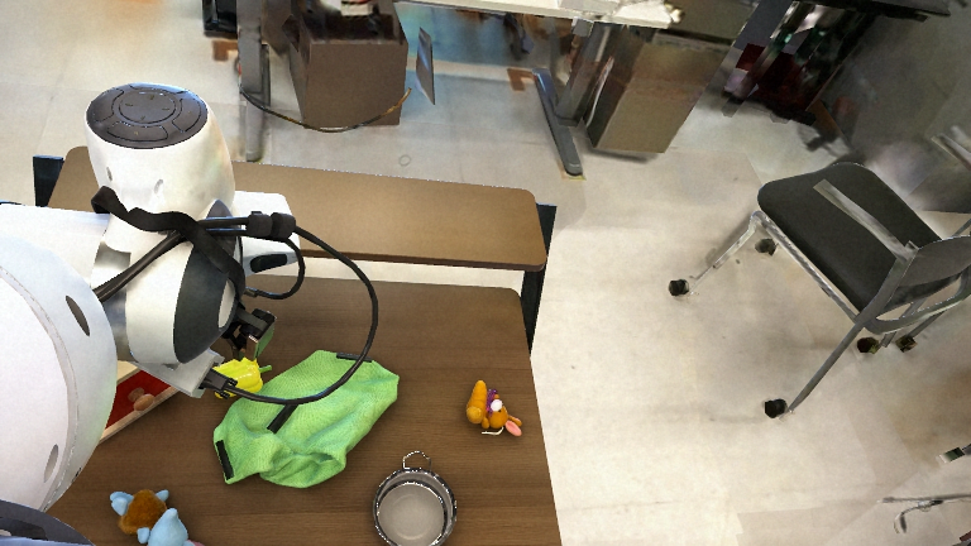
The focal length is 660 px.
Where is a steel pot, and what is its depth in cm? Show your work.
Pixel: (422, 504)
Edge pixels: (374, 498), (454, 498)
Apparent size = 454 - 374 = 80 px
Physical size ~ 9.6 cm
Distance = focal length * physical size / apparent size = 660 * 9.6 / 80 = 79.2 cm
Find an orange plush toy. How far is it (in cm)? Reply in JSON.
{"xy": [487, 410], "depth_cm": 88.3}
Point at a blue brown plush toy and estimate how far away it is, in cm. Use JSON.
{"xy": [154, 522], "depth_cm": 71.1}
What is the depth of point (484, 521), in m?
0.824
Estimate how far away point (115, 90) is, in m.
0.421
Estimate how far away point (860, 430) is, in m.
1.990
